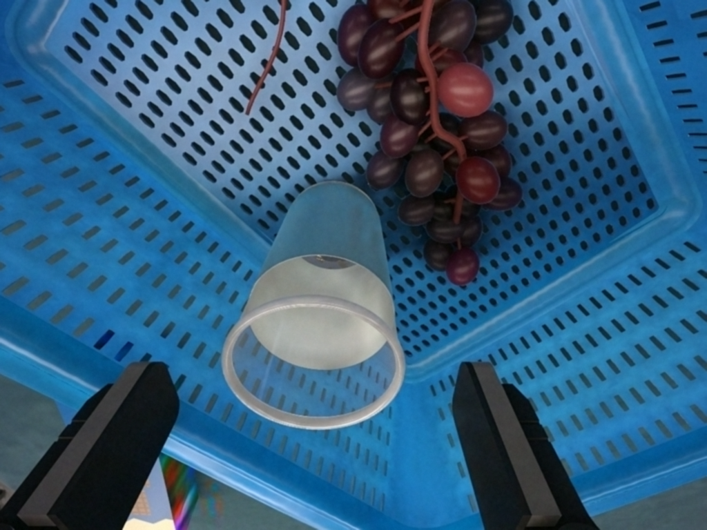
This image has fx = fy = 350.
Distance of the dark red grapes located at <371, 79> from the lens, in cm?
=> Looks like 13.5 centimetres.
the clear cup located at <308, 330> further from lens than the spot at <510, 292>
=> No.
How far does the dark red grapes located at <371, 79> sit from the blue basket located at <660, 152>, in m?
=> Roughly 0.149 metres.
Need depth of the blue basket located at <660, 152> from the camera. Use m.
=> I'd say 0.170 metres.
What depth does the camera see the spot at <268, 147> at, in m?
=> It's roughly 0.168 metres from the lens.
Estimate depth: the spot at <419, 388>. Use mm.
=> 237 millimetres, roughly.
